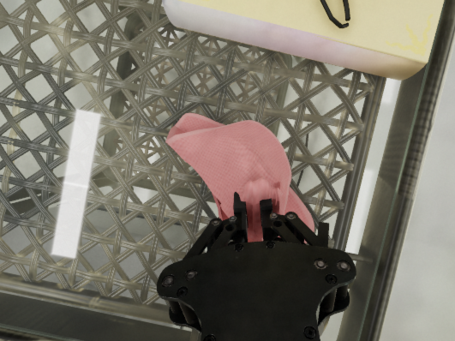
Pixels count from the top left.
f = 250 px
<question>Sideways adjustment for the black framed eyeglasses @ (340, 26)?</question>
<answer>Right: 7.4 centimetres</answer>
<question>Looking down the gripper's axis, how far ahead of the tips is the black framed eyeglasses @ (340, 26)?</question>
<answer>9.0 centimetres</answer>
